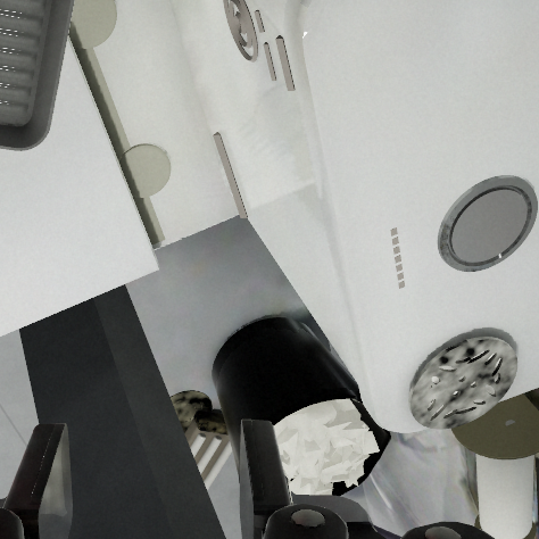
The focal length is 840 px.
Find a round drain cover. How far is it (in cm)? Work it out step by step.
Position in the image: (452, 384)
Edge pixels: (416, 420), (509, 345)
Size in the image = sqrt((509 - 416)^2 + (420 - 345)^2) = 119 px
Actual size: about 8.1 cm
Distance from the camera = focal length * actual size / size in the image = 840 * 8.1 / 119 = 57.2 cm
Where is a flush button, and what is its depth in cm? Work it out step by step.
Position in the image: (491, 208)
Edge pixels: (457, 255), (519, 193)
Size in the image = sqrt((519 - 457)^2 + (255 - 193)^2) = 88 px
Actual size: about 5.0 cm
Distance from the camera = focal length * actual size / size in the image = 840 * 5.0 / 88 = 47.7 cm
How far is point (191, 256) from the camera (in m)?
1.405
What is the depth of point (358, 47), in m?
0.419
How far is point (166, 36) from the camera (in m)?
0.757
